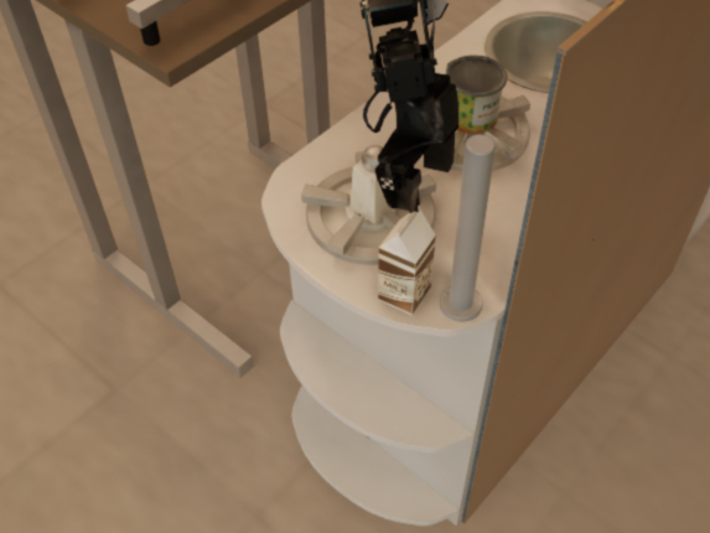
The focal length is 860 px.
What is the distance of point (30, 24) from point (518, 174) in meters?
0.657

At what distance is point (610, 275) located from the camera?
1.069 m

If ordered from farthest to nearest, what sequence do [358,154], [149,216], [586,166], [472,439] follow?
1. [149,216]
2. [472,439]
3. [358,154]
4. [586,166]

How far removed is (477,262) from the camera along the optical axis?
0.746 meters

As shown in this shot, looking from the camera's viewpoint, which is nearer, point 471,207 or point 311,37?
point 471,207

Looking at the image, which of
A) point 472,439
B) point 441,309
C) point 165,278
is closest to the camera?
point 441,309

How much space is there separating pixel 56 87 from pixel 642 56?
2.687 ft

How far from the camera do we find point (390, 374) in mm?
1030

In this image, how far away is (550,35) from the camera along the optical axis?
1.105 meters

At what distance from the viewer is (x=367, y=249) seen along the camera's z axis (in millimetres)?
839

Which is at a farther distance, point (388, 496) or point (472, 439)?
point (388, 496)

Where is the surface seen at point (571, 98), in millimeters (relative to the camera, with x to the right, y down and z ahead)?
(160, -124, 627)

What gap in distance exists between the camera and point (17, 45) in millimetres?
1138

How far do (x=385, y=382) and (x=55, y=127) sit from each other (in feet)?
1.989

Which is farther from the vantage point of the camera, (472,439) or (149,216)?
(149,216)

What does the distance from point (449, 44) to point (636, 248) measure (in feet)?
1.180

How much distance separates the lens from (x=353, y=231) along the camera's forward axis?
83.6 centimetres

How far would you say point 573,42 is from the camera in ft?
1.883

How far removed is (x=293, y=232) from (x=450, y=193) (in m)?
0.171

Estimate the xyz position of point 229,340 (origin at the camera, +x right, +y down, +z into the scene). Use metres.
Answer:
(-0.195, 0.115, 1.353)

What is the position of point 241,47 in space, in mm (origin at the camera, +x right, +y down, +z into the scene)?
(-192, -369, 1459)

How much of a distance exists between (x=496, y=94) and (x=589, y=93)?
24.8 centimetres

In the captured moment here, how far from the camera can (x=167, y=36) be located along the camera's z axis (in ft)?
3.038
